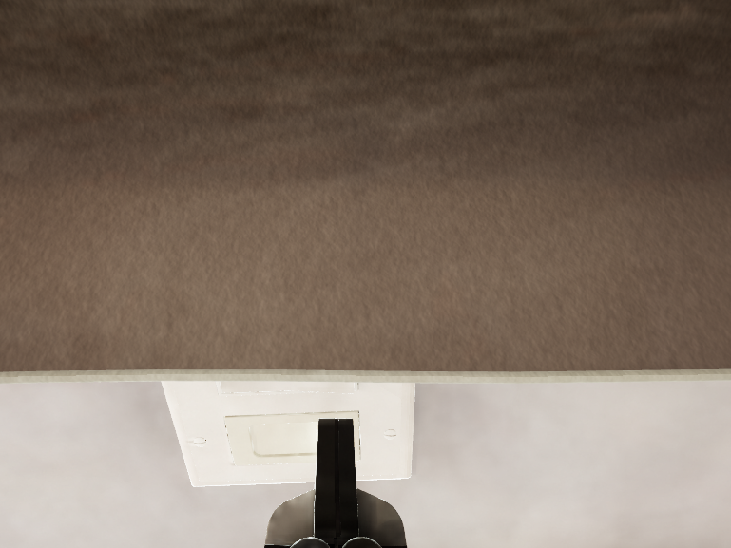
Operator: Advance the TCP 90 mm along its approach direction: would it remain short of the point at [111, 100]? Answer yes or no.
Robot: No
Operator: Must the end effector translate rightward to align with the point at [611, 131]? Answer yes or no.
Robot: Yes
Operator: How much further along its pointing direction must the tool tip go to reach the level of the point at [611, 131] (mm)? Number only.
Robot: 46
Operator: By how much, and which way, is the point at [111, 100] off to the side of the gripper (mm)? Number only. Use signs: + is right.
Robot: -76
Operator: right shift needed to reach the point at [72, 461]? Answer yes or no.
Robot: No
Operator: What is the projected distance from the fingertips to the point at [72, 461] along the approach direction (mm)? Number only.
Robot: 40
